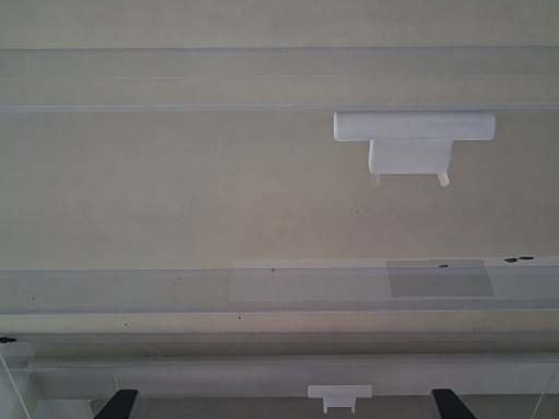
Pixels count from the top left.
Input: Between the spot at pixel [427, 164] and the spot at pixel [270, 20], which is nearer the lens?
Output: The spot at pixel [427, 164]
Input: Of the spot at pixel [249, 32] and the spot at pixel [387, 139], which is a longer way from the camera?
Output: The spot at pixel [249, 32]
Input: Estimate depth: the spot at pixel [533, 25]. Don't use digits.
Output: Two hundred eighteen millimetres
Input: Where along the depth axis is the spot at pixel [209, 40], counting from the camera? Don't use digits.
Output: Two hundred twenty-two millimetres
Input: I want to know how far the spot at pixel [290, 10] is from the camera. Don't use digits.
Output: Two hundred fifteen millimetres
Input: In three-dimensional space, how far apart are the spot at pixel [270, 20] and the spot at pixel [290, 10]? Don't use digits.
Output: Eight millimetres
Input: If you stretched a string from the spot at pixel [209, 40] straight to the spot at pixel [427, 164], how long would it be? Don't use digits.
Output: One hundred twenty-five millimetres
